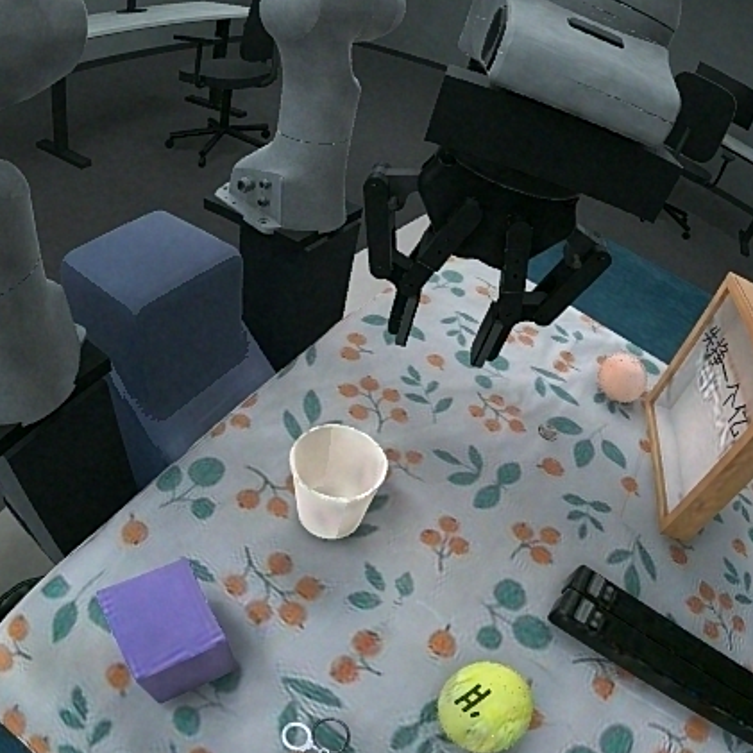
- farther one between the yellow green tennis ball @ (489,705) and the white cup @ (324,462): white cup
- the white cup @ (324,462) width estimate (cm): 7
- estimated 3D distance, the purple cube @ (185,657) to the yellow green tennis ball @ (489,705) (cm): 20
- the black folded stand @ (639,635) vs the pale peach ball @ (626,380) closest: black folded stand
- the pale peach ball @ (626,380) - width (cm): 6
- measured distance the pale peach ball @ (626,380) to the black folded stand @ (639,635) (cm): 33
